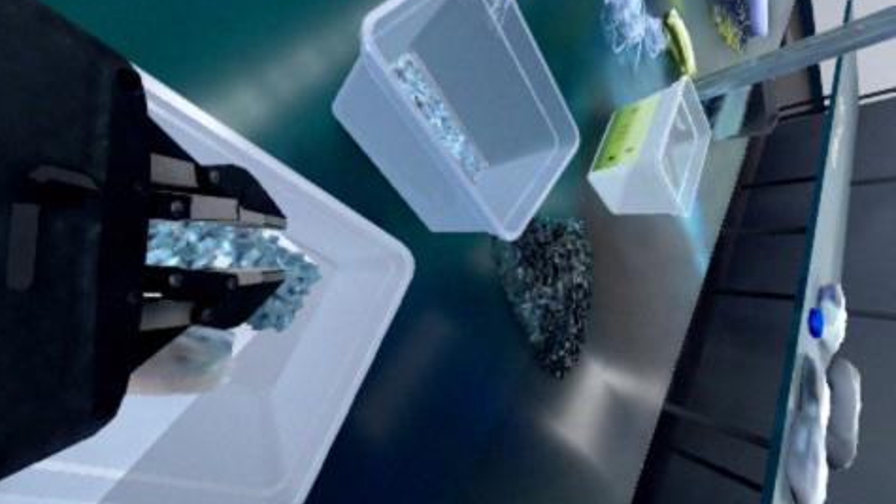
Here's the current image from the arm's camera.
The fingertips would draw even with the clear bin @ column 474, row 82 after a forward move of 0.178 m.
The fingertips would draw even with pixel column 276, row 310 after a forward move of 0.097 m.
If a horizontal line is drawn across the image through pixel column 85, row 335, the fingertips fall above it.
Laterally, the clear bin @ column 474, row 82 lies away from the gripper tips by 0.135 m right.
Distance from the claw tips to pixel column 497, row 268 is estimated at 0.335 m.
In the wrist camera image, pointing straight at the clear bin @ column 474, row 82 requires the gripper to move up.
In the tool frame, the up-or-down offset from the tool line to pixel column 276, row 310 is 0.051 m down.
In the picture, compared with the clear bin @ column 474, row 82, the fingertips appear lower.
